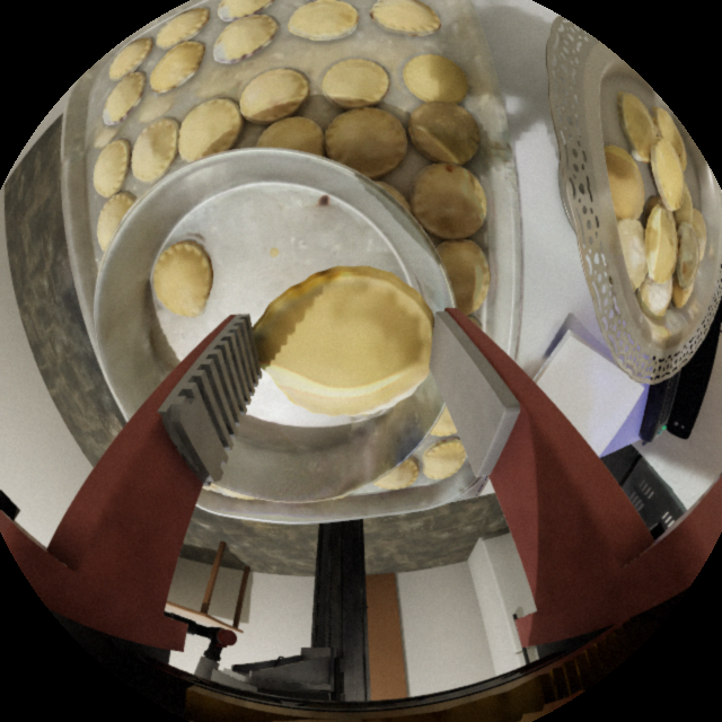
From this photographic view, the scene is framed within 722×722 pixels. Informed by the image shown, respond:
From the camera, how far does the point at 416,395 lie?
196mm

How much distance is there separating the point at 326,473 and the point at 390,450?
64 mm

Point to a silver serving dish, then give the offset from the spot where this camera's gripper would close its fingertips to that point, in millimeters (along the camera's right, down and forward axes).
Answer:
[653, 340], offset (211, -9, 38)

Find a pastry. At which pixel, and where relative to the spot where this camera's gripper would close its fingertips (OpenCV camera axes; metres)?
(382, 142), offset (0.019, -0.139, 0.066)

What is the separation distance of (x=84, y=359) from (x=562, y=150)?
2037 mm

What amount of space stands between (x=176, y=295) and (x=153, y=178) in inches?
4.17

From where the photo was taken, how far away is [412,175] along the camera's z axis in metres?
0.161

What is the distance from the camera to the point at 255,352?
74 millimetres

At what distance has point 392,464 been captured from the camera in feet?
0.623

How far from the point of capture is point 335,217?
157 mm

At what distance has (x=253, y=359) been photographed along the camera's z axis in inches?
2.83

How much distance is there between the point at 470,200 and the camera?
16.0 cm

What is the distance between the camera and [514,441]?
0.038m

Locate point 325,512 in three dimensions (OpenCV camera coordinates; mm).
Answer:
(-42, 179, 289)

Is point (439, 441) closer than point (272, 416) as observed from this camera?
No

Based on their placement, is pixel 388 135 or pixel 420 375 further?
pixel 388 135

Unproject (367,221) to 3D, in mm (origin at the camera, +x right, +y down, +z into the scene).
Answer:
(4, -88, 159)

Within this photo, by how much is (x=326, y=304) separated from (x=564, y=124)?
13.4 centimetres

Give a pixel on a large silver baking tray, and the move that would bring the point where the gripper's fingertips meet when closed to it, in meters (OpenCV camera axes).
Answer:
[322, 58], offset (-0.024, -0.219, 0.037)

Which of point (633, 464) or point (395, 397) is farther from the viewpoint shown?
point (633, 464)
